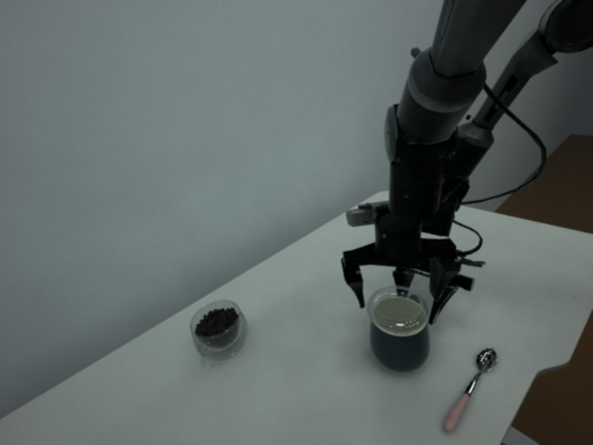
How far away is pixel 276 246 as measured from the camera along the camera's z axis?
908mm

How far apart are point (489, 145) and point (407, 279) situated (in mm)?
251

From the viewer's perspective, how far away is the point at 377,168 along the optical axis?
1142 millimetres

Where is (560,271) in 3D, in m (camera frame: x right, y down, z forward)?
(0.522, 0.097, 0.611)

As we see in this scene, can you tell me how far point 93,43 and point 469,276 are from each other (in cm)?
81.8

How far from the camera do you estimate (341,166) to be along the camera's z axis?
1.010 meters

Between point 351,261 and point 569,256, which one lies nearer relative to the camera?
point 351,261

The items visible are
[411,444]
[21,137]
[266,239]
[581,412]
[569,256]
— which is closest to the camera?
[411,444]

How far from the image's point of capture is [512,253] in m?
0.682

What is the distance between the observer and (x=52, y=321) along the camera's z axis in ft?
1.909

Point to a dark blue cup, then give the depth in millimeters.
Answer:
[393,344], 447 millimeters

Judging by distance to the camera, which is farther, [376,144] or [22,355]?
[376,144]

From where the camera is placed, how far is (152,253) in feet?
2.210

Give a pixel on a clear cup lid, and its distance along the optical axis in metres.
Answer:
(405, 317), 0.460 metres

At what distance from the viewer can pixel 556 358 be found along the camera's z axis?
1.514ft

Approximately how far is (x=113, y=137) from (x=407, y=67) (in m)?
0.990

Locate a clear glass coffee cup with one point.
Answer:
[232,337]

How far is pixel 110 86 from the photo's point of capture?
548 millimetres

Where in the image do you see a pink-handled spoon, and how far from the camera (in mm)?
(489,354), 476 mm

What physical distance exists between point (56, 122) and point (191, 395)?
501 mm

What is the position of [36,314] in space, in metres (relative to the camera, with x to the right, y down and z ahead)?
(-0.472, 0.168, 0.562)
